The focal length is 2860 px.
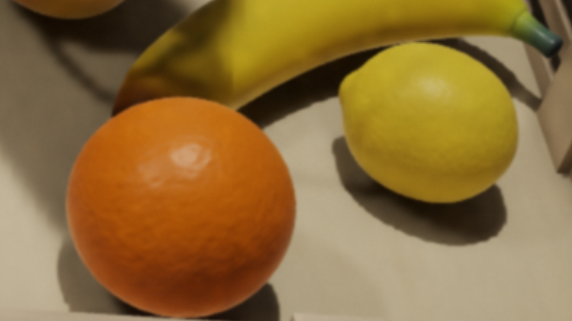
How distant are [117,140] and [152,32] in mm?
138

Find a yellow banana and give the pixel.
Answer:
[288, 18]

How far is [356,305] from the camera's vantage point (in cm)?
94.5

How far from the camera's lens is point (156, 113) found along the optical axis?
0.888m

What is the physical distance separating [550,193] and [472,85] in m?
0.073

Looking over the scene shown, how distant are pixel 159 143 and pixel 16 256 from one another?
0.071 metres

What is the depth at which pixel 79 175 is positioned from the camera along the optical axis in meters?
0.890

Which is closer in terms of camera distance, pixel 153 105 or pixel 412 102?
pixel 153 105

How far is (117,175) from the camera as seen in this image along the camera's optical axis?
87.7cm

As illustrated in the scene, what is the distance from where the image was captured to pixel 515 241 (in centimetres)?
99.1

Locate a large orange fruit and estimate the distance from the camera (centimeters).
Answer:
[180,241], 87.1 centimeters

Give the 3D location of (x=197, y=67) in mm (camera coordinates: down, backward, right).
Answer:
(-31, -955, -29)

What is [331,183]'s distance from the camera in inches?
38.79

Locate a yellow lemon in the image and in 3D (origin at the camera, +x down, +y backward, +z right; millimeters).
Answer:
(457,132), at (-9, -956, 57)

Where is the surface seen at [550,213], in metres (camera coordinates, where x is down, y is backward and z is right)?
(0.019, -1.007, 0.093)

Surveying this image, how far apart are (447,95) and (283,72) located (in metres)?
0.063

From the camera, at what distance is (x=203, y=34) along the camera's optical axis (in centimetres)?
96.6

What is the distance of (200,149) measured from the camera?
2.874ft
